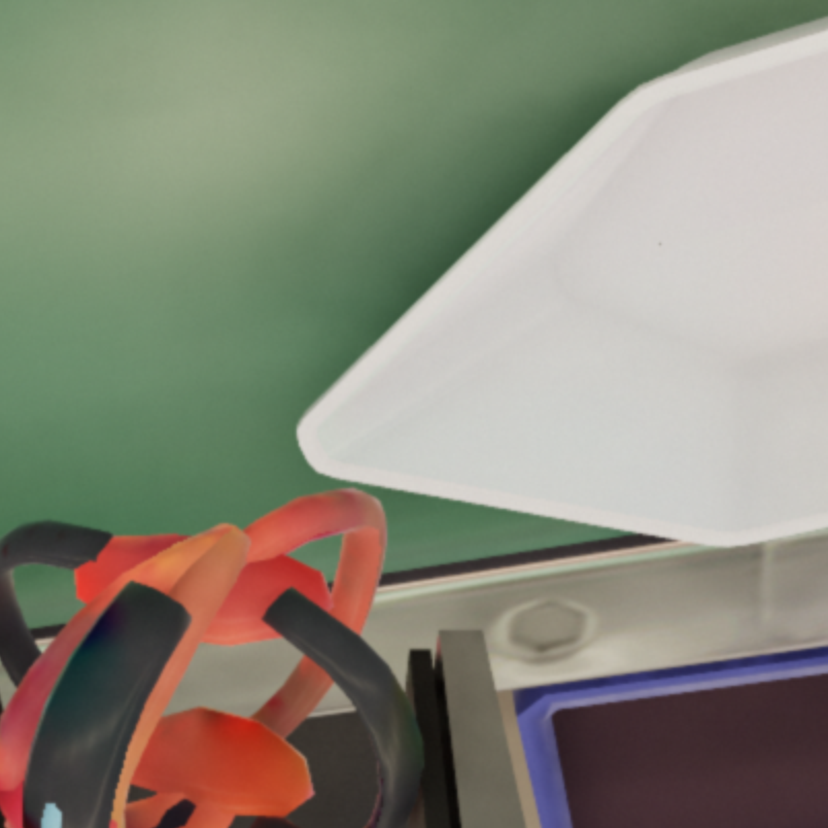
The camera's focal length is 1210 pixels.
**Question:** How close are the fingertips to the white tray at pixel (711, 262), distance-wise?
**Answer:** Around 106 mm to the white tray at pixel (711, 262).

